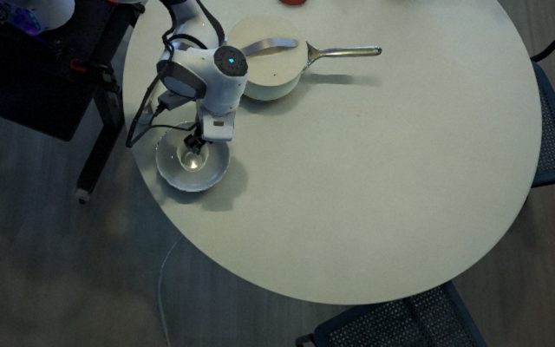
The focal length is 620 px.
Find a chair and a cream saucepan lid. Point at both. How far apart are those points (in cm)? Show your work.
Chair: at (359, 310), depth ≈ 181.7 cm
Cream saucepan lid: at (267, 59), depth ≈ 152.7 cm
Offset across the image ≈ 72.5 cm
Depth offset = 181.7 − 152.7 = 29.0 cm
Distance = √(offset across the image² + depth offset²) = √(72.5² + 29.0²) = 78.1 cm
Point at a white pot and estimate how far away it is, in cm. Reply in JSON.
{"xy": [336, 53], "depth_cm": 156.2}
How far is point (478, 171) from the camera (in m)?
1.646
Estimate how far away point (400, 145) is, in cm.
164.1
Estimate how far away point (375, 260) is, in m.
1.540
